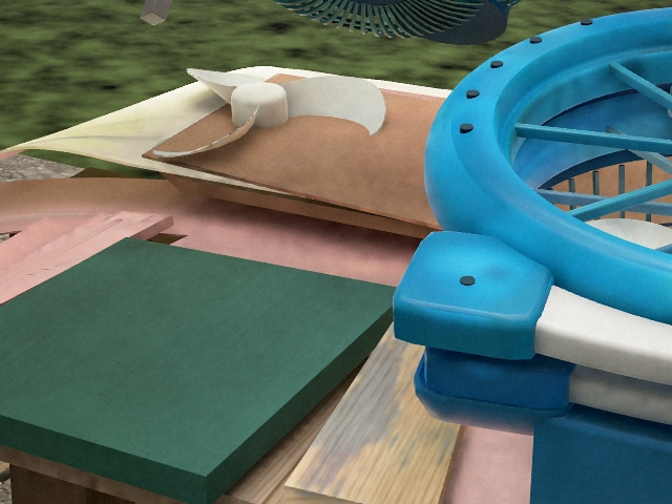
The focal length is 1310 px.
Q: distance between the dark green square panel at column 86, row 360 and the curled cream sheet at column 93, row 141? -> Approx. 310mm
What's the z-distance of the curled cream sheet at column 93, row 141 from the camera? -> Approx. 960mm
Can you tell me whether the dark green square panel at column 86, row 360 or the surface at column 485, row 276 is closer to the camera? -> The surface at column 485, row 276
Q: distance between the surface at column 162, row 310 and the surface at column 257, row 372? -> Approx. 92mm
